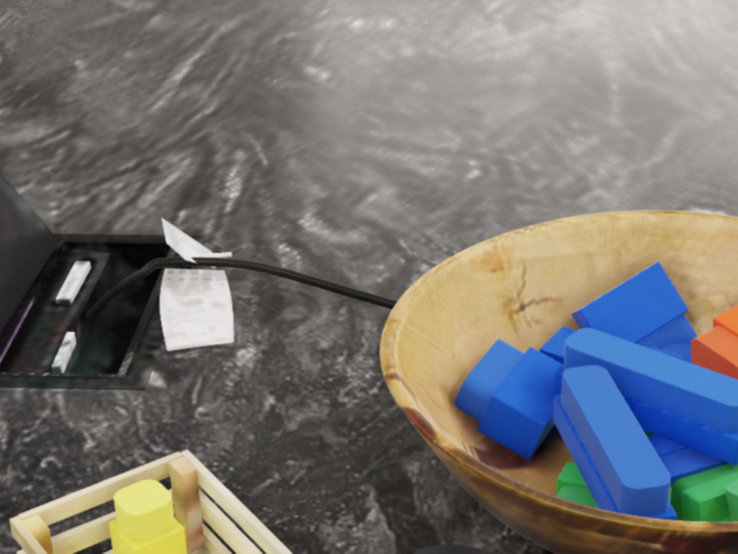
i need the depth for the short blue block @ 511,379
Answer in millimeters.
1013 millimeters.
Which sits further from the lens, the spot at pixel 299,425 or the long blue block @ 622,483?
The spot at pixel 299,425.
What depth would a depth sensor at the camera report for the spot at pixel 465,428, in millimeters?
1010 millimeters.
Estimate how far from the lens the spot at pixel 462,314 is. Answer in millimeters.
1054 millimeters.
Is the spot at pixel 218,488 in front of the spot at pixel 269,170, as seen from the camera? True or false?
True.
